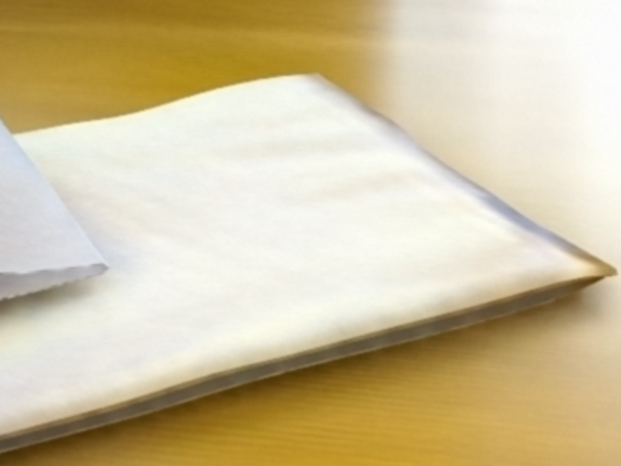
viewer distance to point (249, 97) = 39 centimeters.
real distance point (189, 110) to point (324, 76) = 5 centimeters.
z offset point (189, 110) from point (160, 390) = 11 centimeters.
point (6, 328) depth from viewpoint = 29 centimeters.
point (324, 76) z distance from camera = 42 centimeters.
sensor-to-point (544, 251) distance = 32 centimeters.
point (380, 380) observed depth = 29 centimeters.
